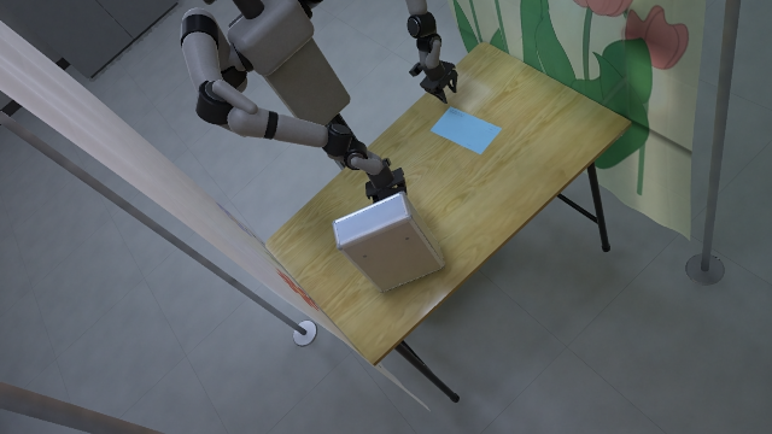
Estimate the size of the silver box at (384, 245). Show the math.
Actual size ~ 21.6 cm
Edge pixels: (350, 261), (427, 227)
Apparent size = sqrt((427 - 350)**2 + (261 - 227)**2) = 84 px
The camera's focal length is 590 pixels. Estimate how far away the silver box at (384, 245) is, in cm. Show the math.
Distance from the camera = focal length * actual size / apparent size = 590 * 21.6 / 84 = 151.7 cm
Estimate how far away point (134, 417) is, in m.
2.648
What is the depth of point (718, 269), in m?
2.001
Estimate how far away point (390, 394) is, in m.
2.237
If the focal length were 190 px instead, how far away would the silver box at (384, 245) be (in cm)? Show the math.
Distance from the camera = focal length * actual size / apparent size = 190 * 21.6 / 84 = 48.9 cm
